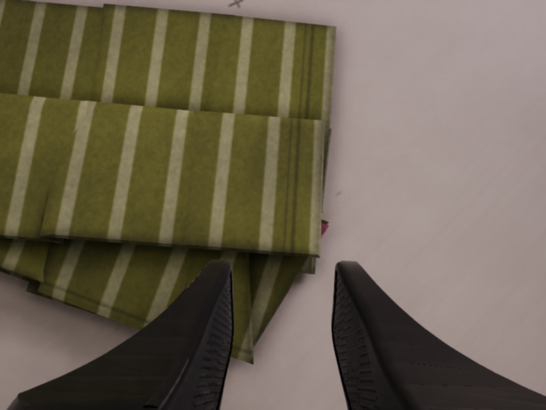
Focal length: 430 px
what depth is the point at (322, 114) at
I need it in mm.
255 mm

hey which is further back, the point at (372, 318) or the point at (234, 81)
The point at (234, 81)

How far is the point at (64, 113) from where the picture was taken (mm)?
233 mm

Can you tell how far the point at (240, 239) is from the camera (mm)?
222 mm

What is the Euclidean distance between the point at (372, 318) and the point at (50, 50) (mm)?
257 mm

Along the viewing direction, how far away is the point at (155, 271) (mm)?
229 mm

